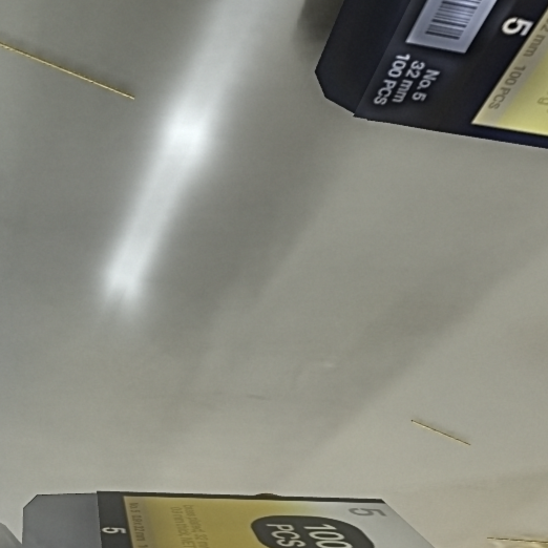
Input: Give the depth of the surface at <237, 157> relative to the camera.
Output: 0.213 m
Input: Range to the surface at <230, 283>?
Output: 0.253 m
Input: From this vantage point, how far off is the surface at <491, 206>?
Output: 0.231 m
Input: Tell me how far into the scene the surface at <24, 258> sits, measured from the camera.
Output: 0.240 m
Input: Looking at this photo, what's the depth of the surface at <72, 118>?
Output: 0.199 m
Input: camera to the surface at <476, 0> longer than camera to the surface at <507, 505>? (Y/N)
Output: N
